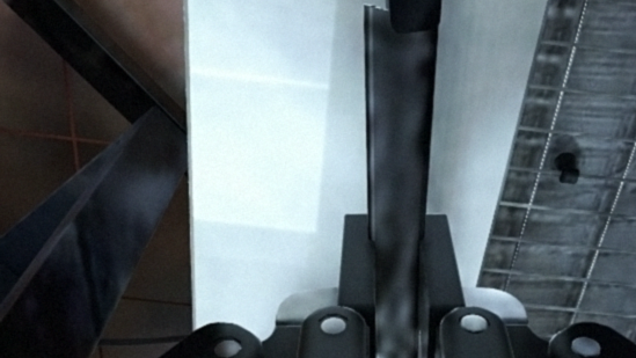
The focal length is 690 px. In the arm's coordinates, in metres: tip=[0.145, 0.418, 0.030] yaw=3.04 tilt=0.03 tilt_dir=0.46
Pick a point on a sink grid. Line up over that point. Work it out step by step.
Sink grid: at (571, 173)
Spot straight below the gripper: (394, 179)
Error right in the image ~ 0.114 m
Error up in the image ~ -0.111 m
Image right, in the arm's axes = (cos(yaw), sin(yaw)) = (cos(3.04), sin(3.04)) = (-0.995, 0.101)
Image up, in the arm's axes = (-sin(yaw), cos(yaw)) = (-0.101, -0.995)
Move = error right * image right + error up * image up = 0.114 * (-0.995, 0.101) + (-0.111) * (-0.101, -0.995) = (-0.102, 0.122) m
Target = tip + move = (0.145, 0.418) + (-0.102, 0.122) = (0.043, 0.540) m
Distance to move = sqrt((-0.102)**2 + 0.122**2) = 0.159 m
Lined up before moving (within 0.02 m)? 0.159 >= 0.02, so no
